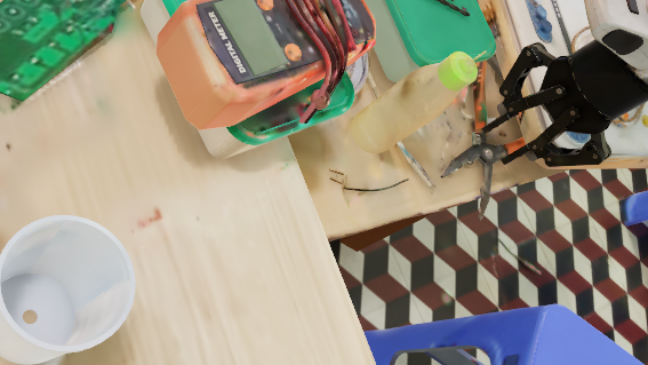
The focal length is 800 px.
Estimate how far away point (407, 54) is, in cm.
85.1
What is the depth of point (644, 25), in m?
0.679
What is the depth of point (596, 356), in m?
1.111
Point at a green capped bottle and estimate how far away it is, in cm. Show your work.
Location: (382, 113)
Edge pixels: (389, 89), (416, 130)
Span in pixels = √((416 - 389)² + (130 - 89)²) = 49 px
Physical span ≈ 4.8 cm
Depth = focal length · physical span / span in pixels = 800 · 4.8 / 49 = 78.4 cm
